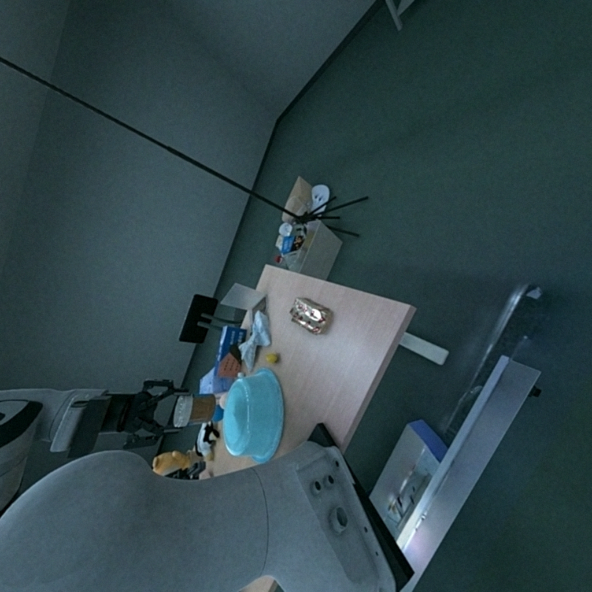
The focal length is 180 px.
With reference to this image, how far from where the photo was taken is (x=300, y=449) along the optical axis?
0.361m

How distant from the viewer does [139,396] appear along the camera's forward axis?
1.375 feet

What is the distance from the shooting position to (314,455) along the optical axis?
1.082 ft

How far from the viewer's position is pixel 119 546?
14.8 cm

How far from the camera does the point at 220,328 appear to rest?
1.212 meters

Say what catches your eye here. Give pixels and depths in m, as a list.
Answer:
- gold snack bar (307, 318): 0.481 m
- light blue bowl (242, 420): 0.486 m
- swivel chair (192, 325): 1.135 m
- open box (244, 296): 0.759 m
- thin dark pole (206, 169): 1.142 m

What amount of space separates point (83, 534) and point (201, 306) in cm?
108.4

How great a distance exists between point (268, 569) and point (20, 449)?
408 mm

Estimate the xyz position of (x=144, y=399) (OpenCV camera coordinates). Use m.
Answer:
(-0.346, 0.237, 0.422)

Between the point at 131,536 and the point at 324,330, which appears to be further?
the point at 324,330

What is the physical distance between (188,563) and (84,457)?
14.9 centimetres

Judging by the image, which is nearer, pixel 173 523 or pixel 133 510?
pixel 133 510

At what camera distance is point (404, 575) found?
22.7 centimetres

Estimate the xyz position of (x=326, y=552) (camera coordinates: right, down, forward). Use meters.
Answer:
(0.040, 0.334, 0.240)

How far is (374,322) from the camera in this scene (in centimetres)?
36.5

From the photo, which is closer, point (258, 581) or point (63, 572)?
point (63, 572)

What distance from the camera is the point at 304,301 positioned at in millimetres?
514

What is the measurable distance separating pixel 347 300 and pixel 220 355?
1.890ft
